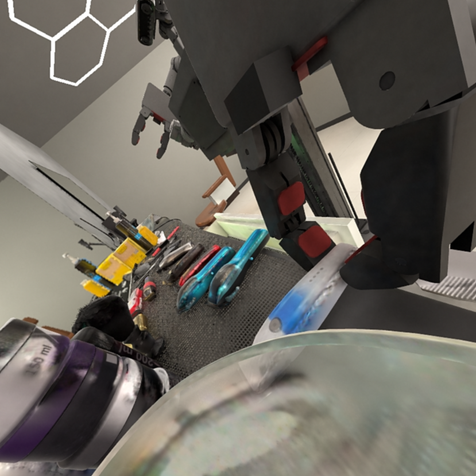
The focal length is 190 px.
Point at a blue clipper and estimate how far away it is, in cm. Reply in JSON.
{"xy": [225, 289], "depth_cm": 31.2}
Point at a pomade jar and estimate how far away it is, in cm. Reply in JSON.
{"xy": [76, 424], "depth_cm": 15.4}
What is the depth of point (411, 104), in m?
0.07
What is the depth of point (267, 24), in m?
0.10
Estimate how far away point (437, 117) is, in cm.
7.2
